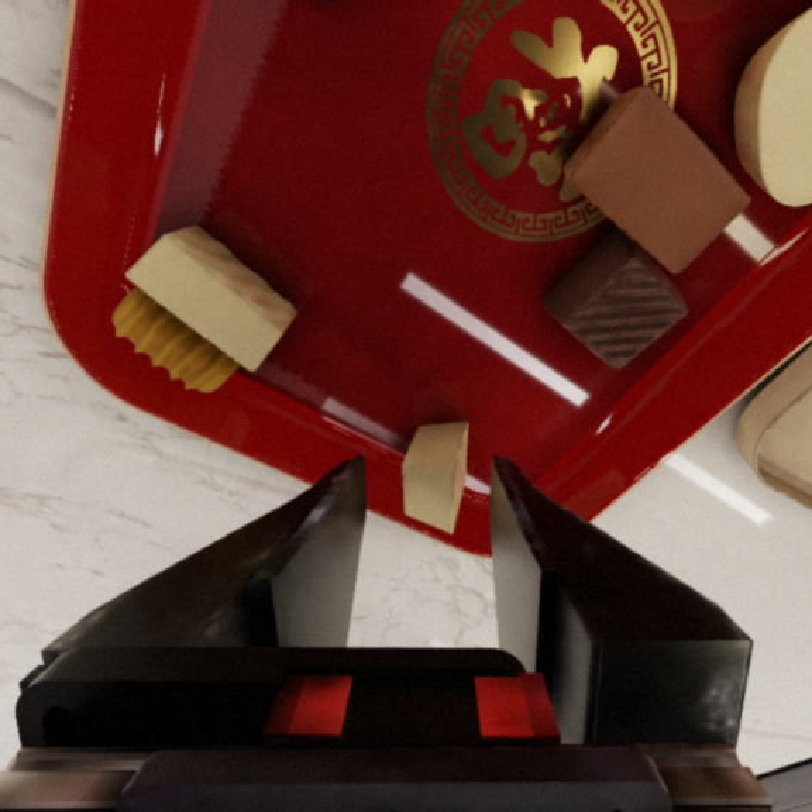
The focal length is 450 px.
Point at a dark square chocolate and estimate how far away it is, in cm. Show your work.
Location: (619, 275)
Opposite edges: (578, 263), (655, 340)
Span in the image = √((655 − 578)² + (340 − 263)²) = 109 px
Physical span ≈ 2.8 cm
Depth = focal length × physical span ÷ span in the image = 450 × 2.8 ÷ 109 = 11.6 cm
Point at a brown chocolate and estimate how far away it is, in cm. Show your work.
Location: (664, 193)
Opposite edges: (597, 122), (714, 238)
Span in the image = √((714 − 597)² + (238 − 122)²) = 165 px
Physical span ≈ 3.7 cm
Depth = focal length × physical span ÷ span in the image = 450 × 3.7 ÷ 165 = 10.1 cm
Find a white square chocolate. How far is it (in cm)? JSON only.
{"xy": [443, 460], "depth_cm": 13.2}
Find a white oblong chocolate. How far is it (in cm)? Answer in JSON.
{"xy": [189, 281], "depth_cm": 10.7}
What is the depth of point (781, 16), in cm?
9.2
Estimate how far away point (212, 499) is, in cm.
18.0
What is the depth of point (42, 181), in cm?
11.7
